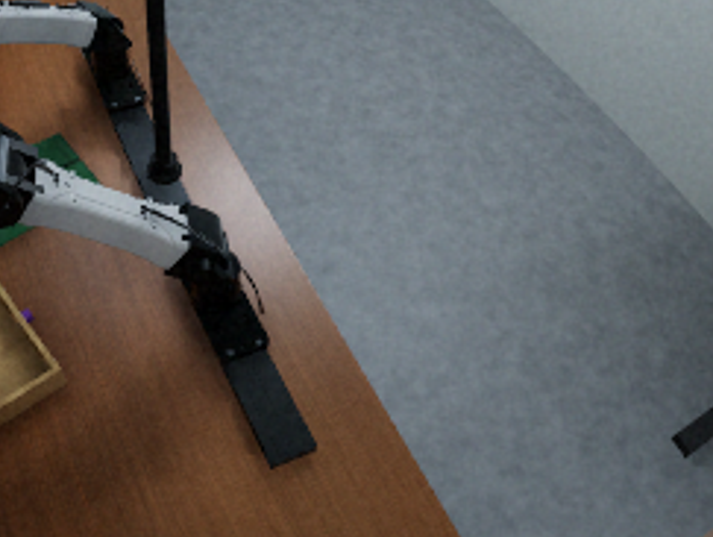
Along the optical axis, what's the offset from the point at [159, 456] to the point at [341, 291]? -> approx. 1112 millimeters
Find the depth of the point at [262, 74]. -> approx. 2442 millimeters
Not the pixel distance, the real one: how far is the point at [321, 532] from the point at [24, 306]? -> approx. 495 millimeters
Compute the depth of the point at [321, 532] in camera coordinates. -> approx. 828 millimeters
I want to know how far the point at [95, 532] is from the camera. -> approx. 776 millimeters
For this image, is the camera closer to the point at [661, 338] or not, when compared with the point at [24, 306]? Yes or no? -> no
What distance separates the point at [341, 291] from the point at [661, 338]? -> approx. 948 millimeters
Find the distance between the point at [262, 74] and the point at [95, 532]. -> approx. 1930 millimeters
